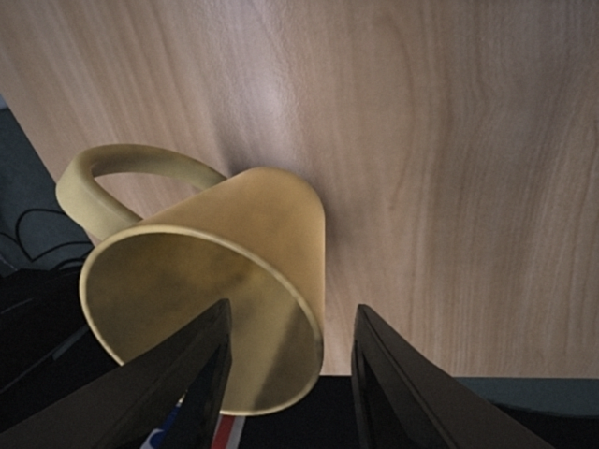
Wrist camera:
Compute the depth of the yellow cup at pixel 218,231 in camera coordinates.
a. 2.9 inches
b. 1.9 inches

a

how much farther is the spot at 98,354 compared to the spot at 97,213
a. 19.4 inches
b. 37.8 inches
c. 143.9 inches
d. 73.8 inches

b

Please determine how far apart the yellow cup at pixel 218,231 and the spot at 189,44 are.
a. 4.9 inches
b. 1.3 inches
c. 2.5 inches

a

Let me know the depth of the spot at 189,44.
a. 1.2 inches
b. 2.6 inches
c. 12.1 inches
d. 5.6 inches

d

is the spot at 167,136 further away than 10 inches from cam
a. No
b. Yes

a

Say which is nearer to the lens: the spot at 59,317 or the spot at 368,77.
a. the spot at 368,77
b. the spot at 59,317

a

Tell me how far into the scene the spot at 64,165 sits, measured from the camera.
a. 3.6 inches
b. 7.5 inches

b

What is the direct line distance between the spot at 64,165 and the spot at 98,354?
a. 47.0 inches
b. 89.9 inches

a

